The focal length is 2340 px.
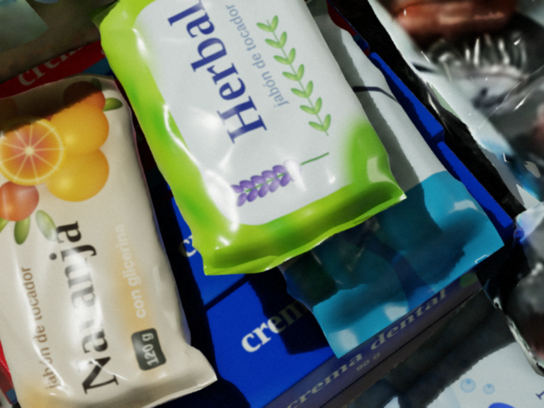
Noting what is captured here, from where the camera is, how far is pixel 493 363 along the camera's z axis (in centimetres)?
70.7

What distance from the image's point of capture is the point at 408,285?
0.684 meters

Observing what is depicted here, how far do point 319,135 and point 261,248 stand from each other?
0.119 ft

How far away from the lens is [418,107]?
71.6 centimetres

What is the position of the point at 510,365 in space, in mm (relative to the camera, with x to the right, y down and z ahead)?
(72, 49, 706)

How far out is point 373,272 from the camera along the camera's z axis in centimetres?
67.3

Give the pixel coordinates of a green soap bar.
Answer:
(201,105)

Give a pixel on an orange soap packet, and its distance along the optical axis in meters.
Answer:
[49, 231], 0.682 meters

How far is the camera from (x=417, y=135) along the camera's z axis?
692 mm

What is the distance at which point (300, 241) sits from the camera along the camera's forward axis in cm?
65.4

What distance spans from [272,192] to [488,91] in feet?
0.380

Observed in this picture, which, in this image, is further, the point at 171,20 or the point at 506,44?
the point at 506,44

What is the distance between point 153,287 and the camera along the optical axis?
0.675 metres

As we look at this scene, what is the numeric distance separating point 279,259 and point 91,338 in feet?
0.196

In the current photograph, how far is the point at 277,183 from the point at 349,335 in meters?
0.053

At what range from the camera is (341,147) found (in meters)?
0.658

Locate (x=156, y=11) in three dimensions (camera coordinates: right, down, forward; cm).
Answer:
(-3.4, -5.6, 68.2)

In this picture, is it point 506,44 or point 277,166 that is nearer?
point 277,166
